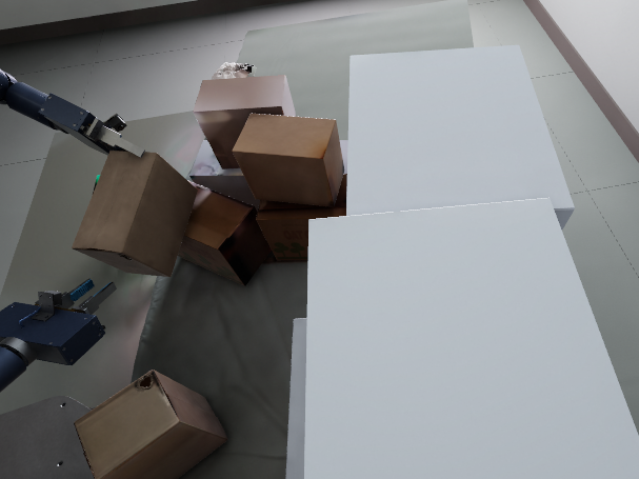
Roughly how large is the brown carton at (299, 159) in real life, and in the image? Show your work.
Actual size ≈ 22.9 cm
Opposite edges: (233, 155), (343, 163)
Size in the image = sqrt((343 - 233)^2 + (163 - 155)^2) = 110 px
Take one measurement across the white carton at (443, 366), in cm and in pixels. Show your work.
Actual size ≈ 30.0 cm
Opposite edges: (306, 378), (608, 353)
Size in the image = sqrt((608 - 306)^2 + (378 - 353)^2) = 303 px
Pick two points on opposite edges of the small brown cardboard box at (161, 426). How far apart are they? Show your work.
Actual size ≈ 23.9 cm
Opposite edges: (91, 473), (205, 397)
Size in the image = sqrt((205 - 91)^2 + (473 - 397)^2) = 137 px
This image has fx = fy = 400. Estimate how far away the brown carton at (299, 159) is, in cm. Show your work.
Distance from the camera = focal length * actual size / size in the image = 400 * 22.9 / 110 = 83.3 cm
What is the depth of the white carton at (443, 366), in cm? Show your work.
Distance from the camera = focal length * actual size / size in the image = 400 * 30.0 / 303 = 39.6 cm
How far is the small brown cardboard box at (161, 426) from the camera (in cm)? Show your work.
Distance from the camera = focal length * actual size / size in the image = 400 * 23.9 / 137 = 69.8 cm
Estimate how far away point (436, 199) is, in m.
0.539
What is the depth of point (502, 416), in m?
0.369
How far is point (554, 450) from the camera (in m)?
0.352
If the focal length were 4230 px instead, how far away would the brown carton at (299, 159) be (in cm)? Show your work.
Distance from the camera = focal length * actual size / size in the image = 4230 * 22.9 / 110 = 880.6 cm
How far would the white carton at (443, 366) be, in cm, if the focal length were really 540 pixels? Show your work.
Distance from the camera = focal length * actual size / size in the image = 540 * 30.0 / 303 = 53.5 cm
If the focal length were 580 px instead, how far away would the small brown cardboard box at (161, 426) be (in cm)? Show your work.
Distance from the camera = focal length * actual size / size in the image = 580 * 23.9 / 137 = 101.2 cm
